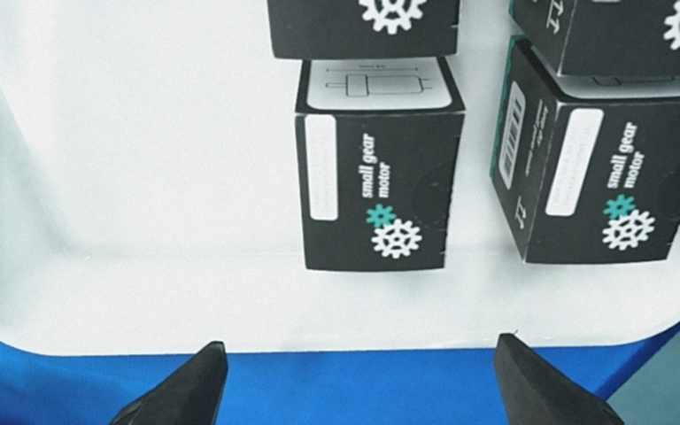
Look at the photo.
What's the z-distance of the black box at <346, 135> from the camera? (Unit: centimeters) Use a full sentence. The estimated depth of the black box at <346, 135> from the camera is 14.9 centimetres.
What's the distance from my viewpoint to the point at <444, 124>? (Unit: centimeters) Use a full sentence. The point at <444, 124> sits 14.7 centimetres from the camera.
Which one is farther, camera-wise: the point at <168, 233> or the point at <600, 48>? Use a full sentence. Ranking the point at <168, 233> and the point at <600, 48> by depth, the farther comes out as the point at <168, 233>.
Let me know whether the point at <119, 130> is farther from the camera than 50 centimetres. no
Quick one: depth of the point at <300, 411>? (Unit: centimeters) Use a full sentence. The point at <300, 411> appears at a camera distance of 33.2 centimetres.
